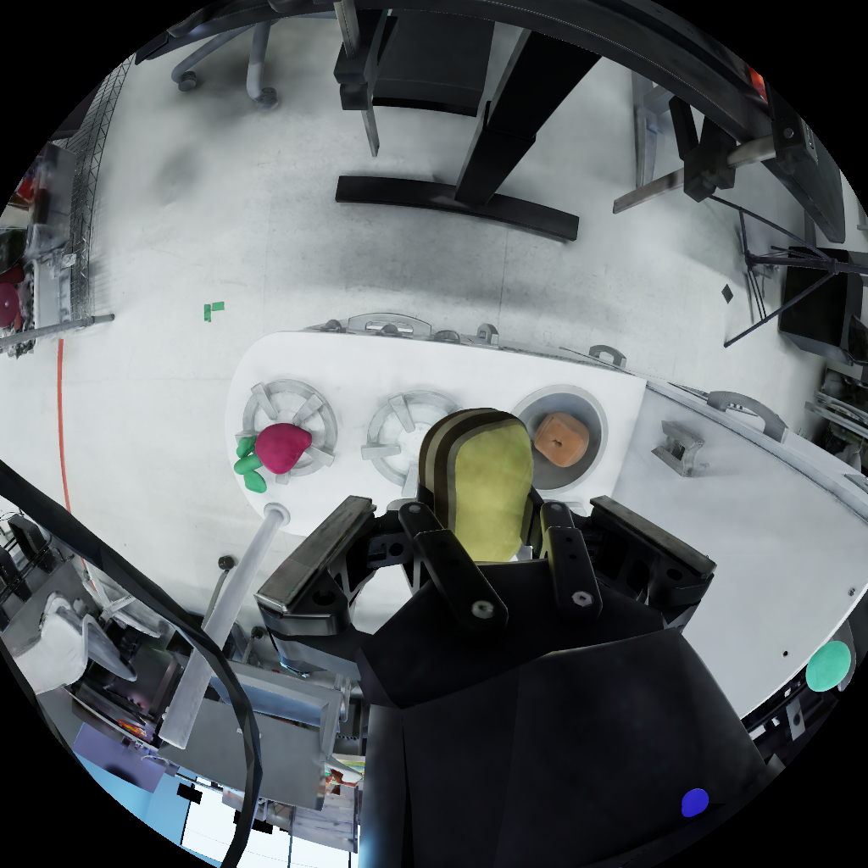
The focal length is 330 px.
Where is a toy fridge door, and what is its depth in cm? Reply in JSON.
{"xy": [802, 457], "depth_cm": 17.1}
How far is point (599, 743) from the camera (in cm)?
2.2
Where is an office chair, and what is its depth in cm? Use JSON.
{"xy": [265, 97], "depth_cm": 46.1}
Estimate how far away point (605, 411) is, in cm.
42.0
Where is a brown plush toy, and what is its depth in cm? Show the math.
Position in the image: (555, 441)
Opposite edges: (548, 459), (576, 418)
Size in the image = √((576 − 548)² + (459 − 418)²) = 50 px
Real size ≈ 7.0 cm
Depth = focal length × real size / size in the image = 330 × 7.0 / 50 = 46.2 cm
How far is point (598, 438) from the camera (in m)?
0.44
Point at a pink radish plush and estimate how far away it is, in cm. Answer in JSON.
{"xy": [286, 440], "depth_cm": 35.9}
